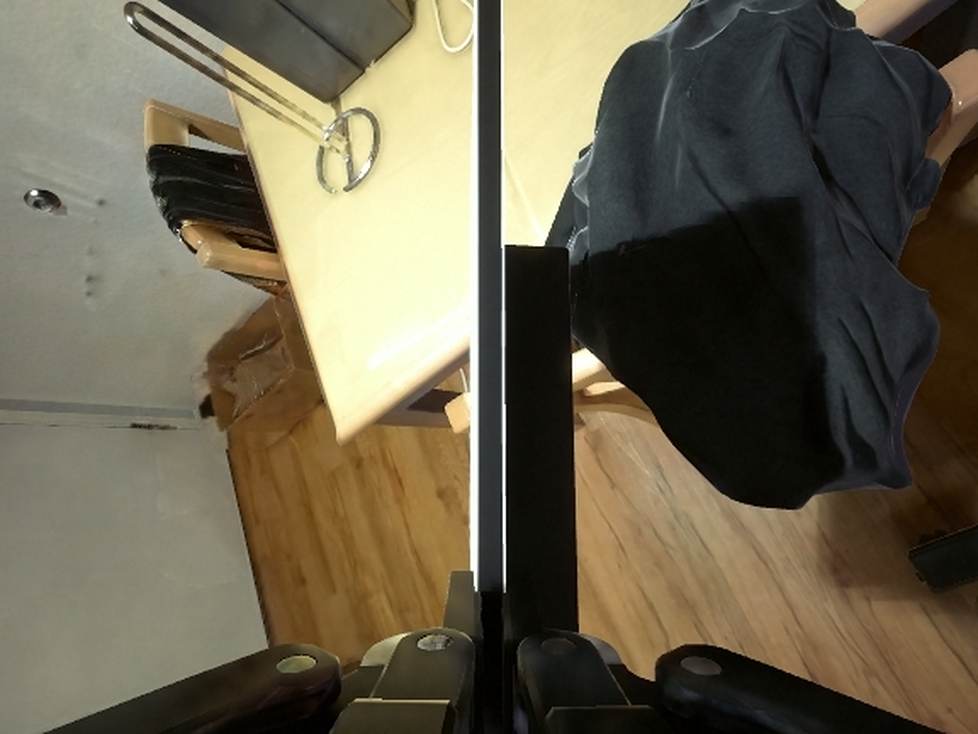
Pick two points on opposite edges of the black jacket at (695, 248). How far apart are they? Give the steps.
True size ≈ 25.3 cm
Edge pixels: (545, 241), (899, 259)
Size in pixels = √((899 - 545)² + (259 - 241)²) = 354 px
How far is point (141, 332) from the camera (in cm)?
172.0
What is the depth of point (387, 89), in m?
0.780
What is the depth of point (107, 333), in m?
1.666
